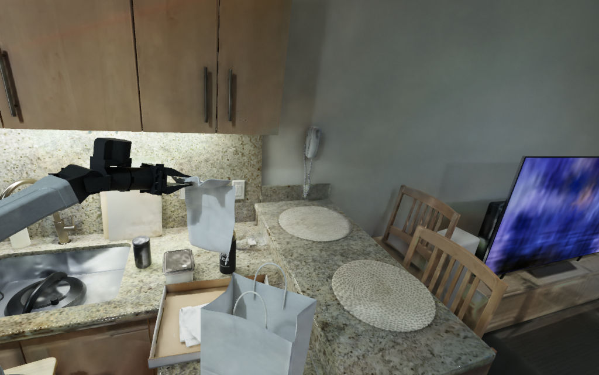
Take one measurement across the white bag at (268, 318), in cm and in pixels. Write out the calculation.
Real span ≈ 26.8 cm
Edge pixels: (200, 318), (313, 318)
Apparent span = 313 - 200 = 113 px
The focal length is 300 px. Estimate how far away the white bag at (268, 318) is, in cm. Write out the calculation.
Depth = focal length × real span / apparent span = 300 × 26.8 / 113 = 71.2 cm
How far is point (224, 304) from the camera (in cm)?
73.8
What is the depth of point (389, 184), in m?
2.062
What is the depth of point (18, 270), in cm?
132.3
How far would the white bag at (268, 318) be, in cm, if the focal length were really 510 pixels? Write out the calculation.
Depth = focal length × real span / apparent span = 510 × 26.8 / 113 = 121.0 cm
